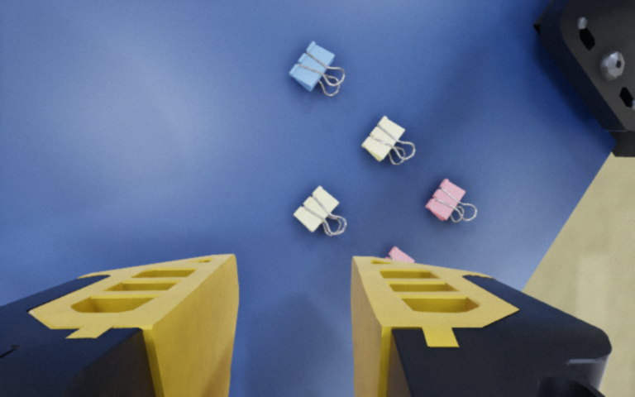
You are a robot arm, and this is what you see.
claw tip to the pink binder clip at (446, 195) distance: 9 cm.
range to the blue binder clip at (312, 63): 16 cm.
fingertips to the yellow binder clip at (313, 214): 5 cm.
pixel (63, 261) forward separation from fingertips along the gripper's axis: 2 cm.
